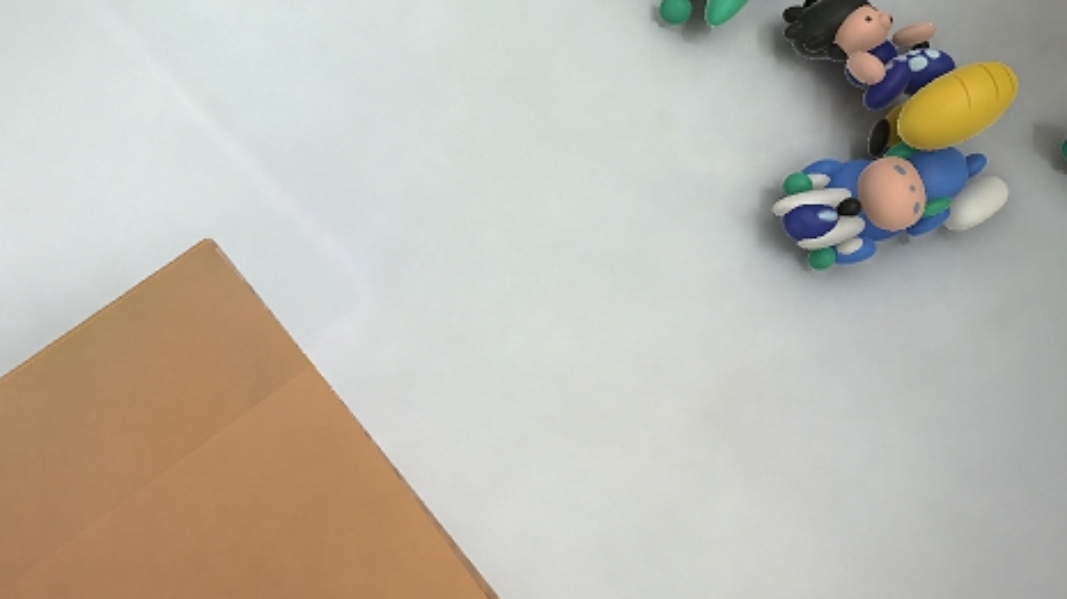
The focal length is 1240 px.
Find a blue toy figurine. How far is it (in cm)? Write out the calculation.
Pixel: (820, 198)
Opposite edges: (784, 228), (984, 166)
Size in the image = sqrt((984 - 784)^2 + (228 - 166)^2) = 209 px
Real size: about 7.2 cm
Distance from the camera = focal length * real size / size in the image = 1240 * 7.2 / 209 = 42.7 cm
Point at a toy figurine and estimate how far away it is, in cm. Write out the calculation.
Pixel: (941, 95)
Opposite edges: (787, 26), (978, 133)
Size in the image = sqrt((978 - 787)^2 + (133 - 26)^2) = 219 px
Real size: about 7.4 cm
Distance from the camera = focal length * real size / size in the image = 1240 * 7.4 / 219 = 41.9 cm
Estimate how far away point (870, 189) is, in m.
0.41
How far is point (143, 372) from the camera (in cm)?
25.1
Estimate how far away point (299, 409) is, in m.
0.24
